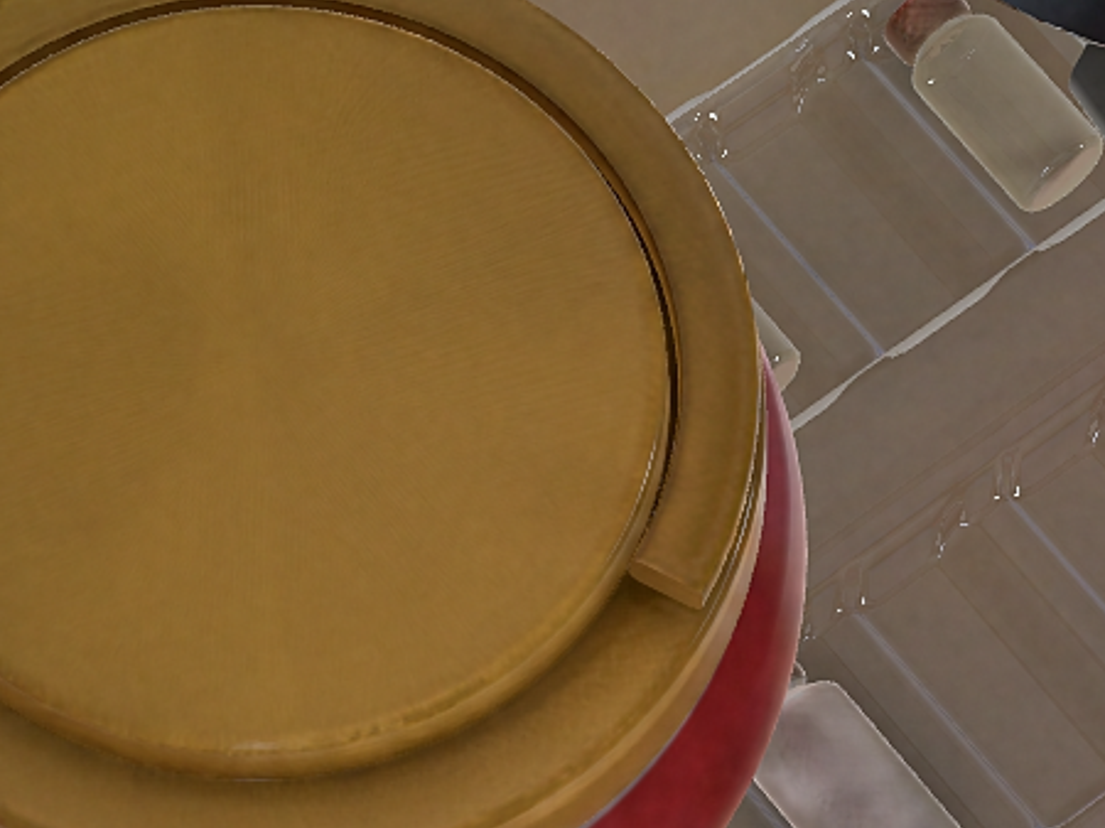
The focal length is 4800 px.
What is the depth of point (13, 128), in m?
0.58
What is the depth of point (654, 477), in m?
0.57
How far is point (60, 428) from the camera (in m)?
0.57
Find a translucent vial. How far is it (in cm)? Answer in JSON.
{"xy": [949, 67], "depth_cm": 82.4}
